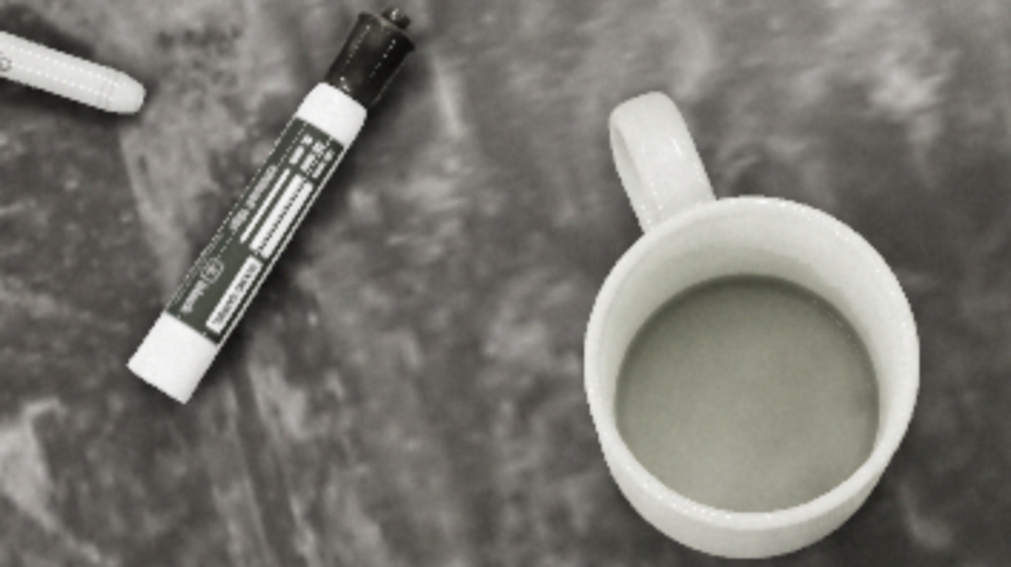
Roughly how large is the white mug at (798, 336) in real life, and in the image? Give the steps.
Physical size: about 8.1 cm
Edges: (593, 313), (919, 350)
Size in the image = sqrt((919 - 593)^2 + (350 - 313)^2) = 328 px
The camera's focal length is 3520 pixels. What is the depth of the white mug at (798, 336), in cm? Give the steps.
Distance = focal length * physical size / size in the image = 3520 * 8.1 / 328 = 86.9 cm
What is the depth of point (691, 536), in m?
0.910
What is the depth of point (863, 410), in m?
0.949
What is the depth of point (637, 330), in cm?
95.0
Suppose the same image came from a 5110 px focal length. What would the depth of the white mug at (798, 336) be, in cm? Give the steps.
Distance = focal length * physical size / size in the image = 5110 * 8.1 / 328 = 126.2 cm
